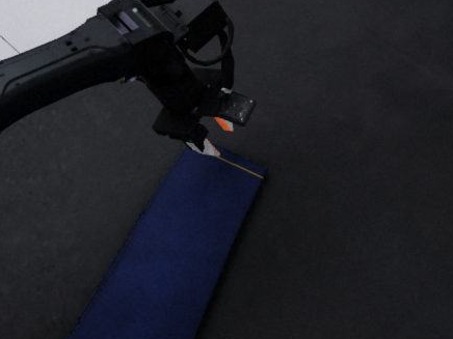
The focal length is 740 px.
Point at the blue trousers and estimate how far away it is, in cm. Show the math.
Position in the image: (140, 301)
Endpoints: (105, 271), (198, 328)
Size in pixels = sqrt((198 - 105)**2 + (328 - 271)**2) = 109 px
Real size ~ 13.8 cm
Depth = focal length * real size / size in pixels = 740 * 13.8 / 109 = 93.7 cm
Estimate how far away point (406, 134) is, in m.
1.021
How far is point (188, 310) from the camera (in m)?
0.910
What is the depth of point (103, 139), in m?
1.063
